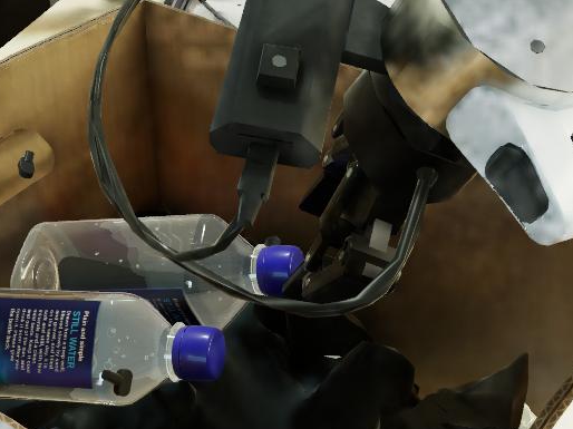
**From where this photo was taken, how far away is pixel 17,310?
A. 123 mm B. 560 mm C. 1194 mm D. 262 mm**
B

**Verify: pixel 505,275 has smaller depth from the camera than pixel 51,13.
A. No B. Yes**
B

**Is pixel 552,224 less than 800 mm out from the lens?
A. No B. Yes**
B

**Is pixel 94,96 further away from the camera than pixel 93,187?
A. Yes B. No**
B

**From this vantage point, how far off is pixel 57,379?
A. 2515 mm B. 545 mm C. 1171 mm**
B

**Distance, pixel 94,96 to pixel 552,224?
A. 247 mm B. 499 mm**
A

